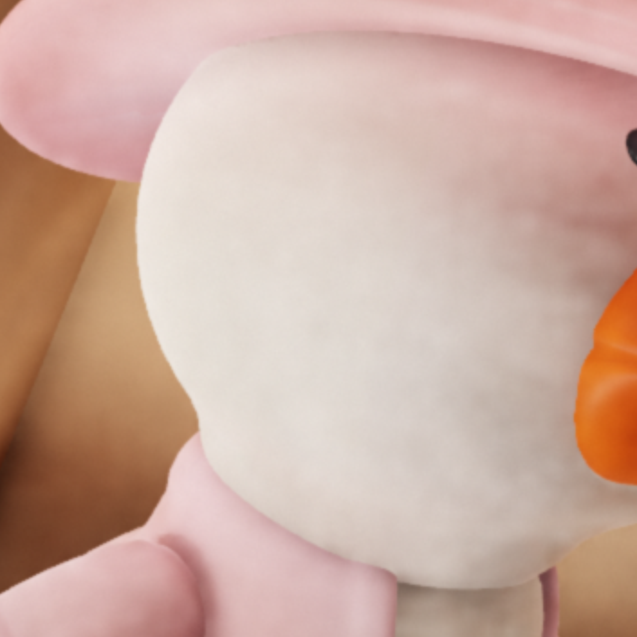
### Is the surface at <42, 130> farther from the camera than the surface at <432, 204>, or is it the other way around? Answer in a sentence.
The more distant is the surface at <42, 130>.

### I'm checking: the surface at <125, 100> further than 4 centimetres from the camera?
Yep

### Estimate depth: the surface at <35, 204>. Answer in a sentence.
The depth is 18.4 centimetres.

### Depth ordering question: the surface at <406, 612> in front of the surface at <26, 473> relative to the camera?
Yep

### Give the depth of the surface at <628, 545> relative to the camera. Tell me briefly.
Somewhere near 20.8 centimetres.

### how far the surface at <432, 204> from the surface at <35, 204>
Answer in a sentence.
That's roughly 14.1 centimetres.

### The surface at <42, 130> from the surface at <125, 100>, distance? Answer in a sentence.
It comes to 0.8 centimetres.

